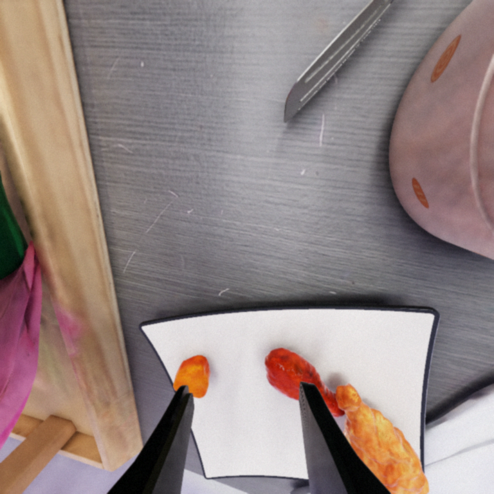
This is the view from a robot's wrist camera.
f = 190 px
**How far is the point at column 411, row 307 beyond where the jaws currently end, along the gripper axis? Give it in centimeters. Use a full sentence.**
To be level with the point at column 411, row 307, the gripper must still advance 3.5 centimeters.

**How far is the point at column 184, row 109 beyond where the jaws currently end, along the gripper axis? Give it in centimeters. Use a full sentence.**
To be level with the point at column 184, row 109, the gripper must still advance 6.1 centimeters.

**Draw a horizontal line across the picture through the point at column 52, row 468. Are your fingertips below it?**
No.

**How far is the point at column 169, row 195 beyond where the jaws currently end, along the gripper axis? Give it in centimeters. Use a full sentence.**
To be level with the point at column 169, row 195, the gripper must still advance 7.8 centimeters.

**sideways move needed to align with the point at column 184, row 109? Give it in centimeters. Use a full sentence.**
Centering the tool tip on the point at column 184, row 109 calls for a sideways translation of 4.2 centimeters to the left.

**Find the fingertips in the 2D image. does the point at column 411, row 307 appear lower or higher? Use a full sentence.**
The point at column 411, row 307 is higher in the 2D image.

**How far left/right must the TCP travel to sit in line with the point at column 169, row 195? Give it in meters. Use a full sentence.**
The arm's lateral step to align the jaws with the point at column 169, row 195 is 0.061 meters to the left.

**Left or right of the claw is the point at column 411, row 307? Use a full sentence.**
To center on the point at column 411, row 307, the arm must translate right.

